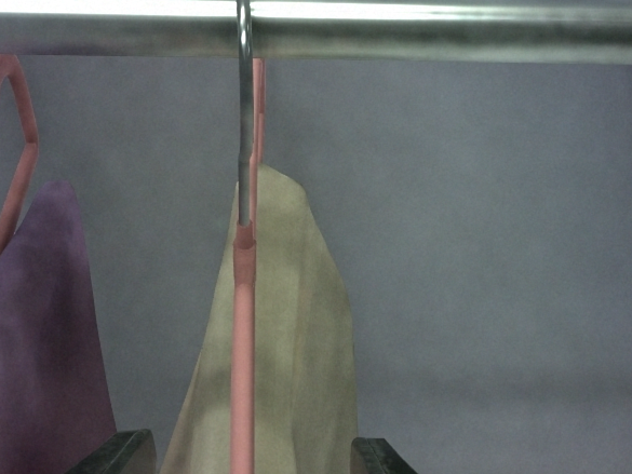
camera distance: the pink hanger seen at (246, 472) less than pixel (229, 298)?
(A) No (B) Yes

B

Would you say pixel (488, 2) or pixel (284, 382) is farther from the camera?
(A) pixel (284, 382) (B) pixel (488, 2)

A

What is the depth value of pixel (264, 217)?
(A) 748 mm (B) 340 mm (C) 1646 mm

B

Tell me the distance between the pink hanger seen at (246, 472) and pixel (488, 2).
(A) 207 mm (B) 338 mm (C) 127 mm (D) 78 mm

C

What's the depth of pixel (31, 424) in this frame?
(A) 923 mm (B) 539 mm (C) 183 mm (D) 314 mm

D

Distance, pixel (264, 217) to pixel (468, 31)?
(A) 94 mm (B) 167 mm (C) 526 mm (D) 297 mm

B

